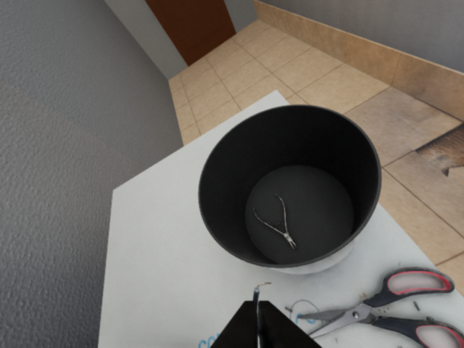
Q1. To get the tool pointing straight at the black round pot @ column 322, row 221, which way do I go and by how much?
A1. 12.7 centimetres right and 0.1 centimetres up, roughly.

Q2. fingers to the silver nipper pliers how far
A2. About 25.1 centimetres from the silver nipper pliers.

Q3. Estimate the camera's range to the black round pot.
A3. 30.6 centimetres.

